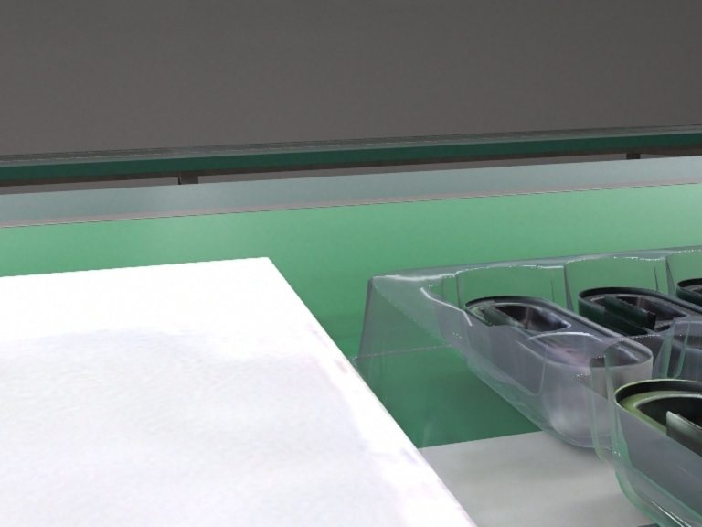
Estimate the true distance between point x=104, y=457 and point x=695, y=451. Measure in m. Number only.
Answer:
0.095
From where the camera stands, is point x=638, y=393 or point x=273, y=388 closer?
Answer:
point x=638, y=393
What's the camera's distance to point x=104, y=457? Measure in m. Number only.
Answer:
0.137
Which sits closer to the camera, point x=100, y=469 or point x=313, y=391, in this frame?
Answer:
point x=100, y=469
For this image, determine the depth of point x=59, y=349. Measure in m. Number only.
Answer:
0.206
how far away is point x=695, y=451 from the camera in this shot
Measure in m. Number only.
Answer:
0.112
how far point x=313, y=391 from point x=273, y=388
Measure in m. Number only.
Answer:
0.009
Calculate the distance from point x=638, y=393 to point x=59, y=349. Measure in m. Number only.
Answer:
0.143
